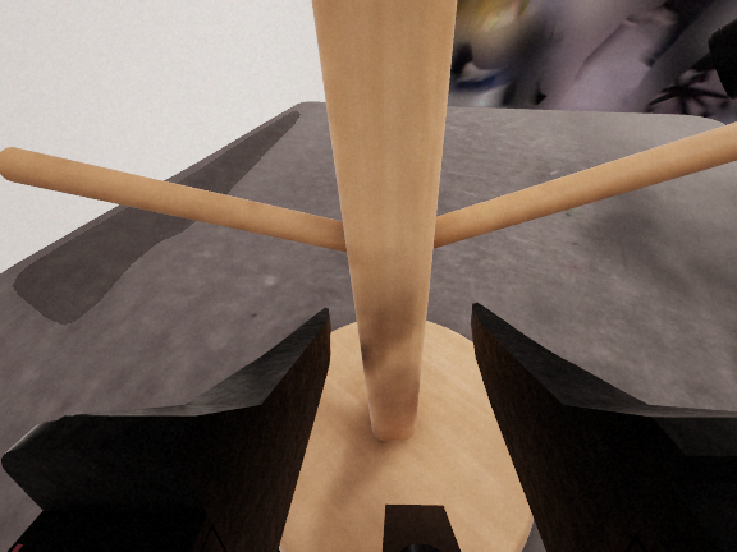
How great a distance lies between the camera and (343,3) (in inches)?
1.87

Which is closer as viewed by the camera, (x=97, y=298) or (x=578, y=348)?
(x=578, y=348)

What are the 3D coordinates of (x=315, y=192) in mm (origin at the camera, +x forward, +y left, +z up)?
(415, 69, 112)

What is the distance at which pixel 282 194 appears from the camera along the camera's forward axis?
1.365 feet

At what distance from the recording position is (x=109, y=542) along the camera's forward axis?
2.04 inches

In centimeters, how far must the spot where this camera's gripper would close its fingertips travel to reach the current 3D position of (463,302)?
14.8

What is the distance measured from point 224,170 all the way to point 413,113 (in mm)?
499

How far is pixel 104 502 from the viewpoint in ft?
0.179

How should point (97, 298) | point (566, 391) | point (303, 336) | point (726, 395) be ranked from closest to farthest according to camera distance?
point (566, 391)
point (303, 336)
point (726, 395)
point (97, 298)

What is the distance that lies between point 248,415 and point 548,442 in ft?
0.227

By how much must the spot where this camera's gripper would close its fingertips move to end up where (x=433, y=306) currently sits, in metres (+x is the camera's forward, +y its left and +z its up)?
(0.131, -0.041, -0.006)

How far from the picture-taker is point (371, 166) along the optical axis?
0.213ft

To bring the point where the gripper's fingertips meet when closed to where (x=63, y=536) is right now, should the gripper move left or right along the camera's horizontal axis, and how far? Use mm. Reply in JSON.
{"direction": "left", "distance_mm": 64}

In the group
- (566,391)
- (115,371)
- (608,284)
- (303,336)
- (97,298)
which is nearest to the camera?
(566,391)

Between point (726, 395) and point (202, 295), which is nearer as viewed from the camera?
point (726, 395)

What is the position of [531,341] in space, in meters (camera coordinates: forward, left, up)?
(0.093, -0.049, -0.020)

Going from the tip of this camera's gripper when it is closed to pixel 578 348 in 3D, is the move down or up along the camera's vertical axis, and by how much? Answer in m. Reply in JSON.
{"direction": "down", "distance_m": 0.032}

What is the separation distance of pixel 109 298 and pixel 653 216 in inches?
21.52

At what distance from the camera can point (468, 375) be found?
0.636 feet

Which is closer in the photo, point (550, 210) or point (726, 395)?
point (550, 210)

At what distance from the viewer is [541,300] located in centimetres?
25.4

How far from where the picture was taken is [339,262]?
306mm

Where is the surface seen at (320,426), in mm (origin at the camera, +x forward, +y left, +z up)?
(177, 27, -85)

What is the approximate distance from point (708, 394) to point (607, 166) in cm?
21.4

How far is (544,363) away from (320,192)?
1.230 feet

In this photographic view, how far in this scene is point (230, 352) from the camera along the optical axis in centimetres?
23.7

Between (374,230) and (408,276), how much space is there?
0.059 ft
